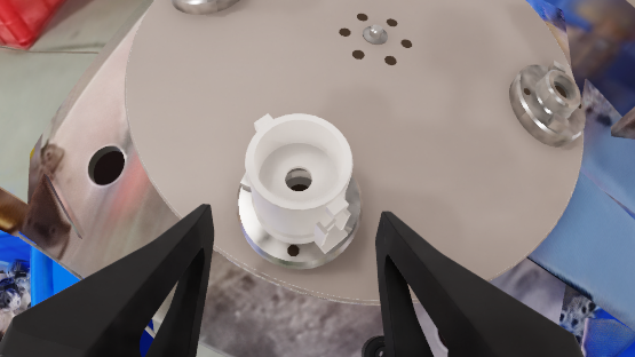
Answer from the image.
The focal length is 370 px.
How much lateral travel brings the tool tip in line with the white plastic cup @ (316, 136)?
=> right: 7mm
How far ahead of your fingertips is the white plastic cup @ (316, 136), counting only the way the gripper faces?
=> 25mm
What is the lateral distance, with direction, from the gripper tips to the spot at pixel (293, 37)?
=> left: 3mm
Project the fingertip-to-spot at pixel (94, 203) vector onto the approach axis: how long is it?
=> 137mm
hand lined up w/ the spot at pixel (476, 221) to within 40mm?
=> no
Is the spot at pixel (476, 221) beyond where the jaws end up after a 60mm advance along their pointing direction?
=> no
